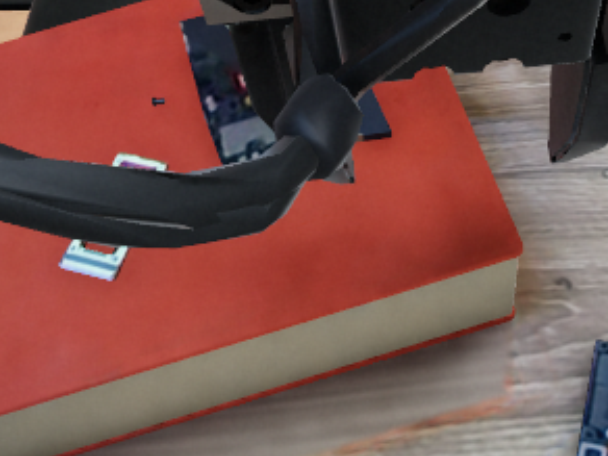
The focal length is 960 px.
Operator: Need the closer of the spot at pixel x=1, y=319 and the spot at pixel x=238, y=38 to the camera.
Robot: The spot at pixel x=238, y=38.
Operator: What's the extra depth of the spot at pixel x=40, y=51 beyond the spot at pixel x=313, y=194?
Robot: 39mm.
Operator: Verify: the spot at pixel x=103, y=230 has smaller depth from the camera than the silver sim tray near x=100, y=265.
Robot: Yes.
Operator: Give the 3D distance separating the silver sim tray near x=100, y=265 and the spot at pixel x=238, y=386.
Robot: 47mm.
Operator: Tell me the distance from the viewpoint to the spot at pixel x=238, y=386.
Robot: 250mm.
Operator: What depth would a depth sensor at the camera report for the spot at pixel x=80, y=232?
Robot: 85mm.
